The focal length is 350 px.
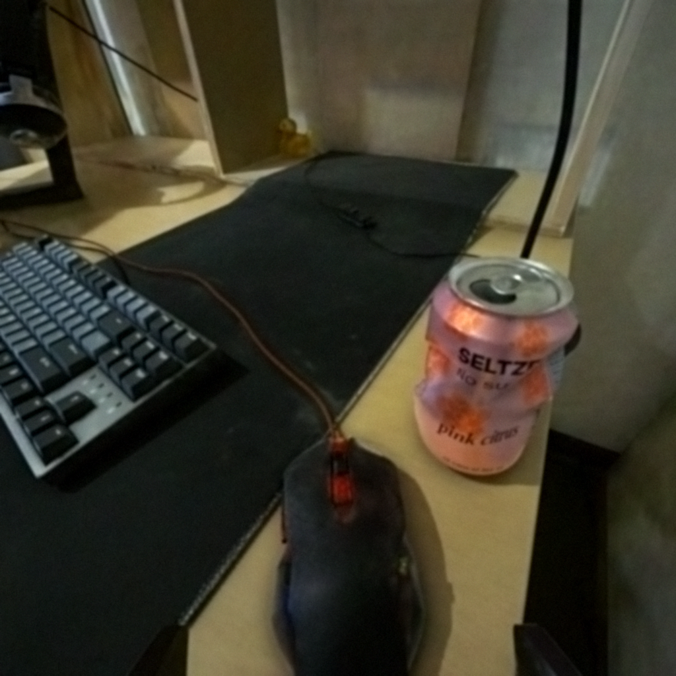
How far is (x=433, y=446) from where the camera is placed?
8.47 inches

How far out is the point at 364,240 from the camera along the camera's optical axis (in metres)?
0.469

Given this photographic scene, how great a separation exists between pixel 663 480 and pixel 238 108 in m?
1.113

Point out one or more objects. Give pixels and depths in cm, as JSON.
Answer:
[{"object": "black gooseneck desk lamp", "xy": [572, 70], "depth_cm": 19.8}, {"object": "pink can", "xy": [490, 364], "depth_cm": 15.5}, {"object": "red mouse cable", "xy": [233, 309], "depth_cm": 34.8}, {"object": "black computer mouse", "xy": [350, 487], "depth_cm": 18.7}]

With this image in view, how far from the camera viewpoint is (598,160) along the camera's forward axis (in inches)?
24.01

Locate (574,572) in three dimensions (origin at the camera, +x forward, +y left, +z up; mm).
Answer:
(839, -565, -560)

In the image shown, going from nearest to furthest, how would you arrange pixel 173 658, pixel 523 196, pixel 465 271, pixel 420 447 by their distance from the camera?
pixel 173 658
pixel 465 271
pixel 420 447
pixel 523 196

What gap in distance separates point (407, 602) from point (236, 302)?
0.981 ft

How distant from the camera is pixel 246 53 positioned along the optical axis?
0.651 meters

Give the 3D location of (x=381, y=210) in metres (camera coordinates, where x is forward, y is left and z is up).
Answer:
(0.521, -0.064, 0.189)

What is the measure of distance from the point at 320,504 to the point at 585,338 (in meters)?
0.849

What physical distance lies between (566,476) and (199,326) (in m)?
1.129

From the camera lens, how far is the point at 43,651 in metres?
0.160

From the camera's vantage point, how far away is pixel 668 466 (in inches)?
27.64

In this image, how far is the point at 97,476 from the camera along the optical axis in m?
0.224

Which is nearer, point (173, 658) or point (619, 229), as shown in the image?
point (173, 658)

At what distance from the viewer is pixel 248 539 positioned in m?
0.194

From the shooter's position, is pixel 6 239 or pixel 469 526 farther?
pixel 6 239
